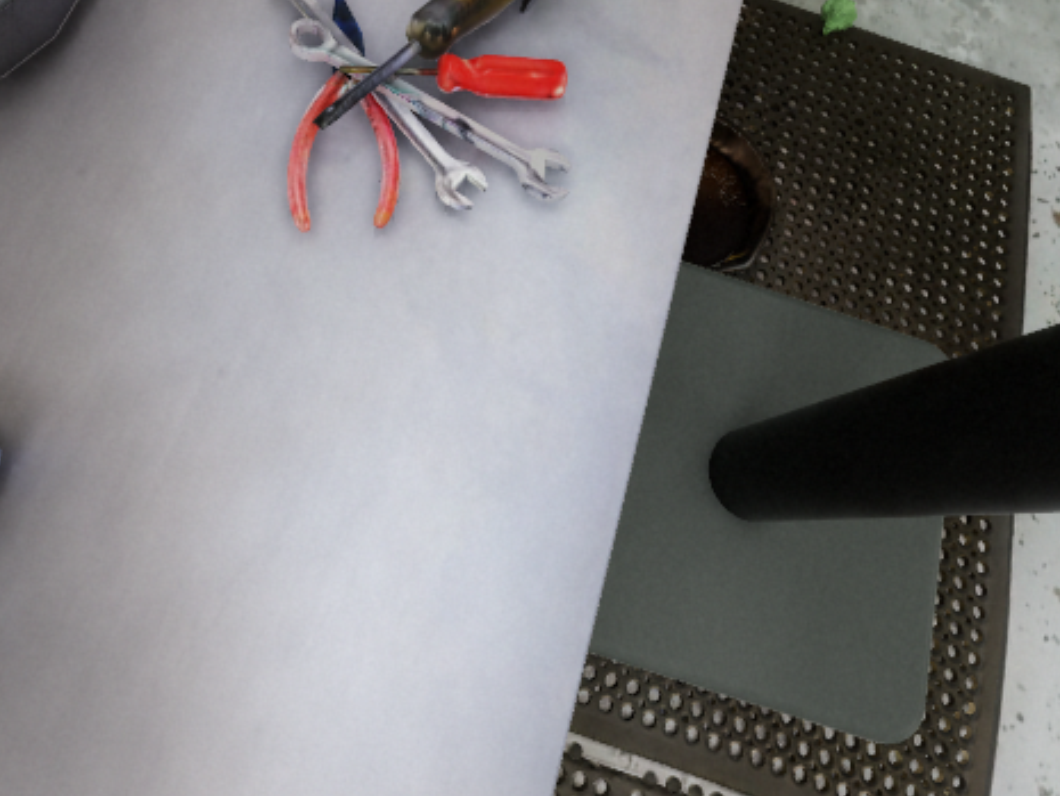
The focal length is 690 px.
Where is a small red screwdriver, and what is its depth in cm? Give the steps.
Pixel: (543, 78)
Opposite edges: (399, 69), (567, 81)
Span in pixels = √((567 - 399)² + (81 - 69)²) = 168 px
Physical span ≈ 8.6 cm
Depth = focal length · physical span / span in pixels = 690 · 8.6 / 168 = 35.3 cm
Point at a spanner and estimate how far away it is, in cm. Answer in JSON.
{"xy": [498, 149], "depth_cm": 34.9}
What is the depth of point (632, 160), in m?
0.371
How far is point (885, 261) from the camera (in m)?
1.378
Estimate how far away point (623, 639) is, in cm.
87.7
